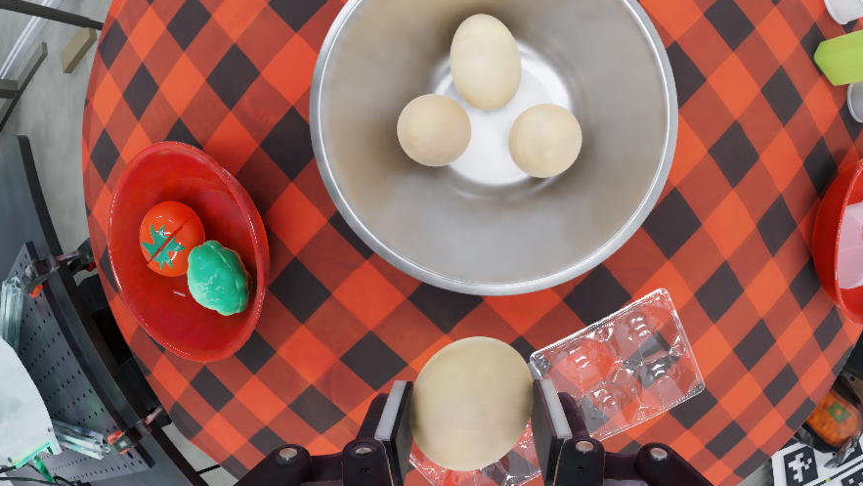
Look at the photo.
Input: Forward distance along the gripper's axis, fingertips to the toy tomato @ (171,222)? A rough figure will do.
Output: Close to 4 in.
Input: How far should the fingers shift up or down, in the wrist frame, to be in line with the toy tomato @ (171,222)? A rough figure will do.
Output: Jog 2 in up.
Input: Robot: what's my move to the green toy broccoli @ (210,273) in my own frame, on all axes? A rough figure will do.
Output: 7 in left, 1 in up and 4 in forward to get there.
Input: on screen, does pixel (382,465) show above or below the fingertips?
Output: Pixel (382,465) appears below the fingertips in the photo.
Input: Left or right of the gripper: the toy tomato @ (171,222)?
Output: Left, I think.
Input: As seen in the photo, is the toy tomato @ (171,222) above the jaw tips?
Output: Yes.
